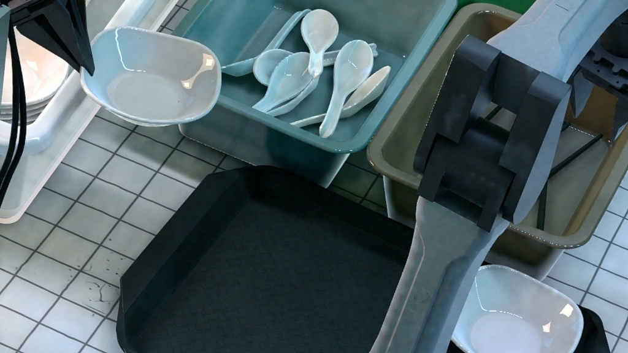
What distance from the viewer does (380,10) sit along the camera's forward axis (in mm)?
2379

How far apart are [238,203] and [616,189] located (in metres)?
0.365

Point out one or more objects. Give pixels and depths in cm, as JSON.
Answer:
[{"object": "white spoon", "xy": [352, 76], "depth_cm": 235.1}, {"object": "white dish", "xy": [172, 92], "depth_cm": 206.6}]

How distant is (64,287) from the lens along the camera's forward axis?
208.1cm

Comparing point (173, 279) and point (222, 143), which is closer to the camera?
point (173, 279)

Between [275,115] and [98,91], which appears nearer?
[98,91]

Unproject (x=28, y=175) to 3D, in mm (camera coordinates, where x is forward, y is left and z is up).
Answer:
(2100, 267, 1)

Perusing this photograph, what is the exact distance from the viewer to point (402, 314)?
1.777 m

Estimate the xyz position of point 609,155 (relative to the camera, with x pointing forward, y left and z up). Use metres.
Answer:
(2.323, -0.305, 0.022)

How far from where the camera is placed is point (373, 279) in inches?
84.39

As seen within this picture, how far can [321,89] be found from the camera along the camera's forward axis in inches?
91.83

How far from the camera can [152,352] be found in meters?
2.033

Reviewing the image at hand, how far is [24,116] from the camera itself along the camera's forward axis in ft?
5.287

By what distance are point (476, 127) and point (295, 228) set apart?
48.8 cm

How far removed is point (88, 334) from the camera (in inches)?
80.41

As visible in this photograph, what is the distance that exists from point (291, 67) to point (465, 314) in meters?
0.364

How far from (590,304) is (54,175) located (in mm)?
535
